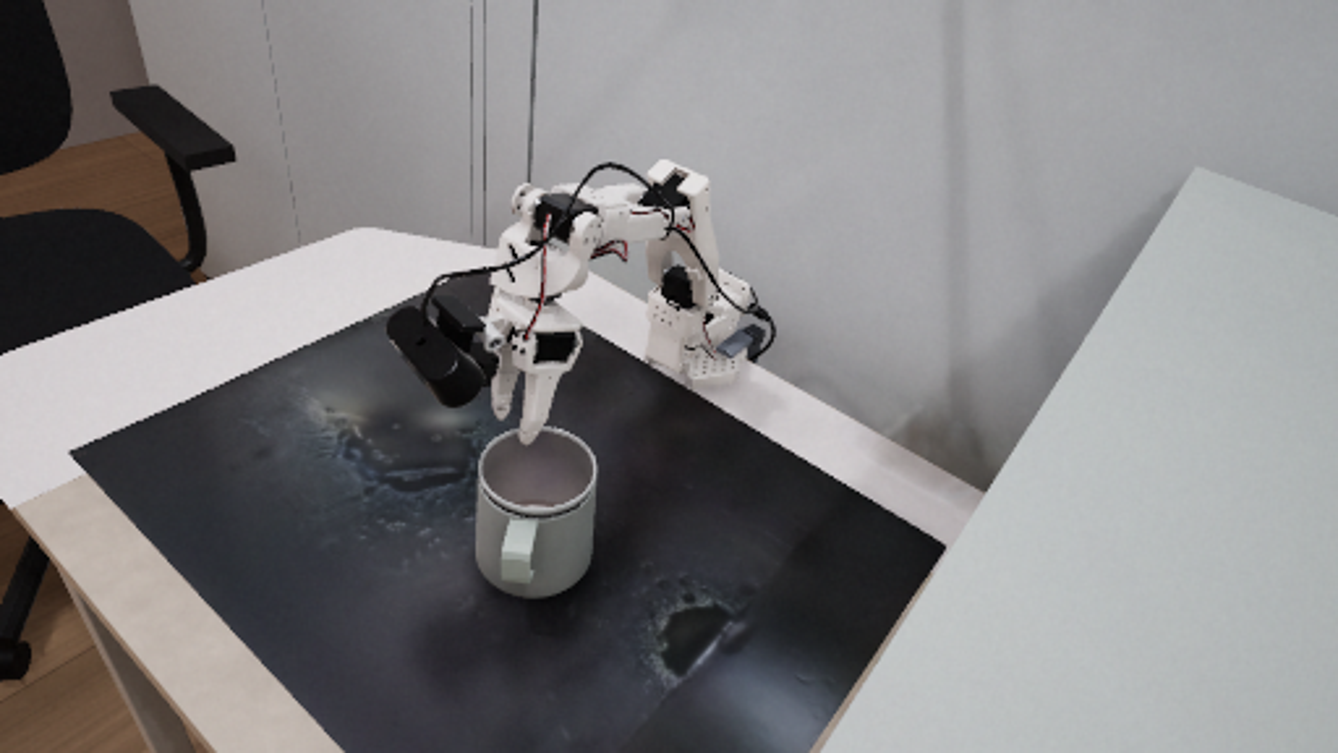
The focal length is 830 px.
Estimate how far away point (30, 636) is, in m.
1.318
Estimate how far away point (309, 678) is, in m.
0.563
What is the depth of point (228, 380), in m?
0.773
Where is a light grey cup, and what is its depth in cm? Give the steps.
Pixel: (557, 521)
Endpoints: (475, 512), (593, 512)
Span in pixels = 593 - 475 = 118 px
Actual span ≈ 8.6 cm
Distance from the camera = focal length * actual span / span in pixels = 830 * 8.6 / 118 = 60.5 cm
